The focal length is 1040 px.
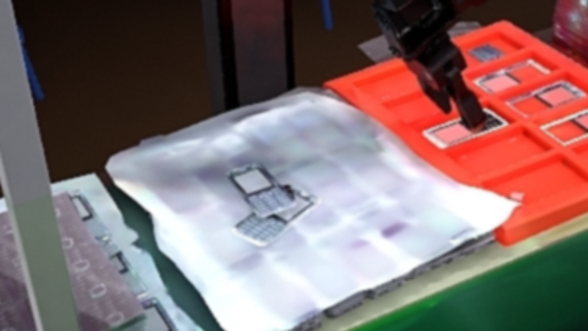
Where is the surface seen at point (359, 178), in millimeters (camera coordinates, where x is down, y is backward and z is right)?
(18, -1470, 93)

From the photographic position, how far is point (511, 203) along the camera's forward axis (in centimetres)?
135.8

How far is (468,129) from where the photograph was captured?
158.3 cm

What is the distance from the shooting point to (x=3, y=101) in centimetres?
88.1

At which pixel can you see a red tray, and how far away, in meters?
(579,176), 1.486 meters

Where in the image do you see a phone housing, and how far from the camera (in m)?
(257,176), 1.471 m

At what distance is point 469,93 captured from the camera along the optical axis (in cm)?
148.1

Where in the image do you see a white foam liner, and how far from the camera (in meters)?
[328, 248], 1.343 meters

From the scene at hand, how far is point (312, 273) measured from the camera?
130.2 cm

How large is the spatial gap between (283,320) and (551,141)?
21.30 inches

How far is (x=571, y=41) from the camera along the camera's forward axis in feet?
5.837

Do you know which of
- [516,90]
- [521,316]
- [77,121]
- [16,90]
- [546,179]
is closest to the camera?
[16,90]

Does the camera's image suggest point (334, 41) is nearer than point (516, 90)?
No

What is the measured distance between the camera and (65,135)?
9.972 ft

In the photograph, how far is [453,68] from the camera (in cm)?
144.6

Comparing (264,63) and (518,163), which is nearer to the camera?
(518,163)

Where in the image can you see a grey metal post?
(29,217)

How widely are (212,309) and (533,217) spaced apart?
17.88 inches

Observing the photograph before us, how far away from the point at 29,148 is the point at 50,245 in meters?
0.112

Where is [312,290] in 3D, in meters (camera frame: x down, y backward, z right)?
(0.154, -1.275, 0.023)

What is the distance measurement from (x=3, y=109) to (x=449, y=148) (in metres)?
0.799
